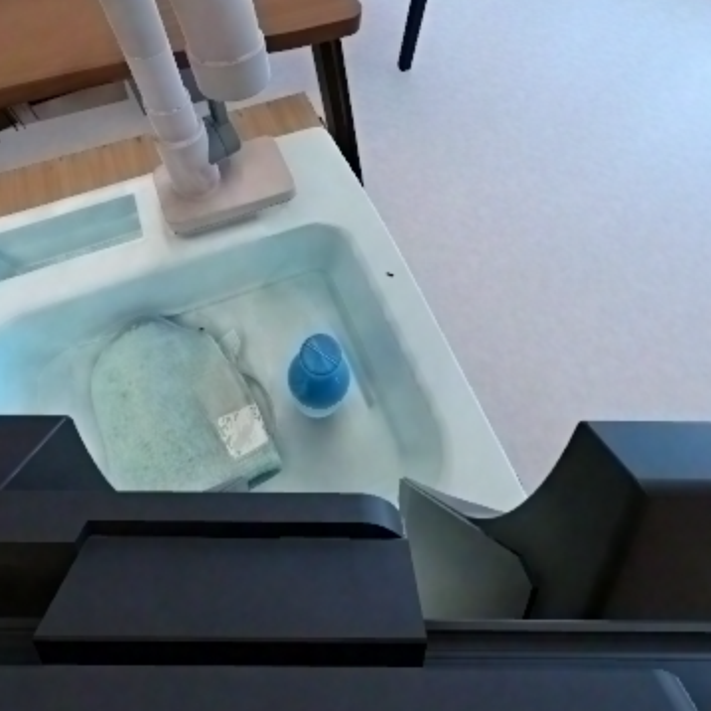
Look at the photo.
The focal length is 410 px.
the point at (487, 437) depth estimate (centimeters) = 21.6
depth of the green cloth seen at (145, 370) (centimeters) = 24.5
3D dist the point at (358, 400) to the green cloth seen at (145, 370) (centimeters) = 13.1
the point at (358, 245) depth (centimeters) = 23.3
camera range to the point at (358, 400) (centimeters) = 27.3
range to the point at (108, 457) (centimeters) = 24.3
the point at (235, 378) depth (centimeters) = 25.9
